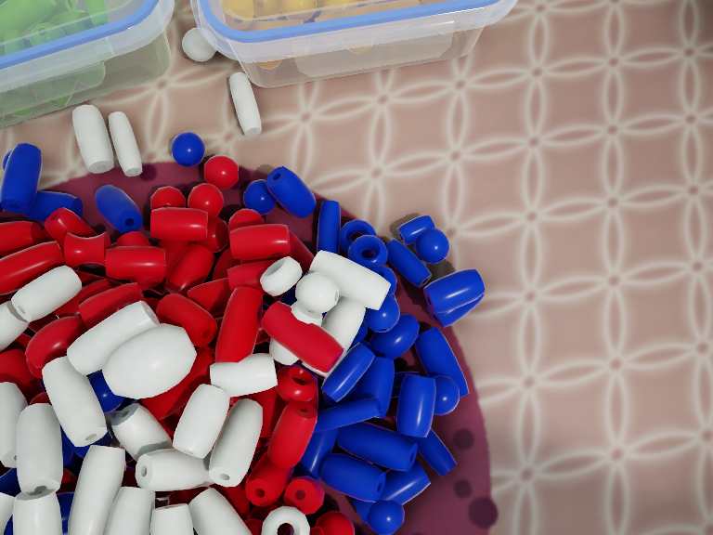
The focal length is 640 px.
**Question:** The point at (488, 345) and the point at (155, 448): which is further from the camera? Answer in a sentence.
**Answer:** Between the point at (488, 345) and the point at (155, 448), the object deeper in the scene is the point at (488, 345).

**Question:** In terms of distance to the camera, which is greater: the white cylinder located at (250, 106) or the point at (150, 389)? Answer in a sentence.
**Answer:** Between the white cylinder located at (250, 106) and the point at (150, 389), the greater distance from the camera belongs to the white cylinder located at (250, 106).

**Question:** Checking: how far is the point at (333, 209) from my camera right now? Answer in a sentence.
**Answer:** The z-distance from the camera to the point at (333, 209) is 295 mm.

**Question:** Calculate the distance from the white cylinder located at (250, 106) to the point at (488, 345). Answer in a sentence.
**Answer:** From the white cylinder located at (250, 106) to the point at (488, 345) it is 160 mm.

**Question:** The point at (333, 209) and the point at (46, 261): distance? Answer in a sentence.
**Answer:** The distance of the point at (333, 209) from the point at (46, 261) is about 124 mm.

**Question:** Looking at this photo, what's the depth of the point at (399, 371)? Answer in a sentence.
**Answer:** The point at (399, 371) lies at roughly 285 mm from the camera.

